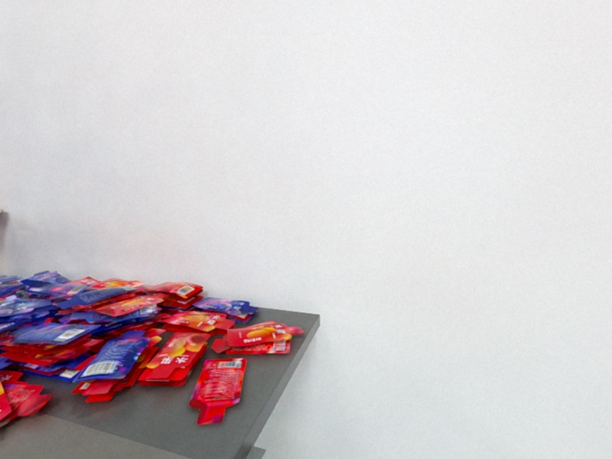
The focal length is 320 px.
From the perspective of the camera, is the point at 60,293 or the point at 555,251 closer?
the point at 555,251

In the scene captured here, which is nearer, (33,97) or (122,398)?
(122,398)

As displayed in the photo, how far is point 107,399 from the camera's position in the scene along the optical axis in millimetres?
433

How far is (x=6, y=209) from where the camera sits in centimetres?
97.4

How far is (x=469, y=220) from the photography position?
0.585 meters

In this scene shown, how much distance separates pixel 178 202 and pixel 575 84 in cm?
79.9

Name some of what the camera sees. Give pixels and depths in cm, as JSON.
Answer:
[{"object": "heaped blue sachet", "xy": [5, 310], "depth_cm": 57.0}, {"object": "heaped red sachet", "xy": [189, 344], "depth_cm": 53.6}]

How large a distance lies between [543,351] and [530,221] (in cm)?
24.0

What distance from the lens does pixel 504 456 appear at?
2.073 ft

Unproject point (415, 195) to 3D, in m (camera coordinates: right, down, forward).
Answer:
(0.207, -0.064, 0.607)

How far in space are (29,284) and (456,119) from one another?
0.913 meters

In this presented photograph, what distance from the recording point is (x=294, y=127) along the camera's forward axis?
0.659 m

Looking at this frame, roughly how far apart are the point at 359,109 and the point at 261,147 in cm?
21.7

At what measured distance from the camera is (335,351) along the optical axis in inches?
27.92

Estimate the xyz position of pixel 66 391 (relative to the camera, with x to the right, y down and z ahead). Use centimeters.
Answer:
(-34.1, 23.1, 45.8)

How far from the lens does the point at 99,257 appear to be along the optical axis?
886 millimetres

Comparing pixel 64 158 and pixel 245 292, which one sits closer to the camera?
pixel 245 292

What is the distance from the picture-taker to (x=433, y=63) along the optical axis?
1.850 ft
